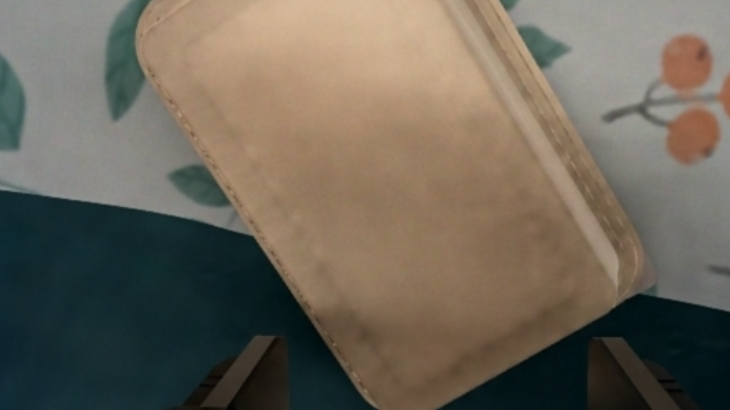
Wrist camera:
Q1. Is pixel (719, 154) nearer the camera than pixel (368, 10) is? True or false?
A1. False

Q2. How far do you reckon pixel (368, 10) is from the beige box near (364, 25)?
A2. 0.004 m

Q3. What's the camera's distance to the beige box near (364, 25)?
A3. 0.164 m

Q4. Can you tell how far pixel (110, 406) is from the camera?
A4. 0.254 m

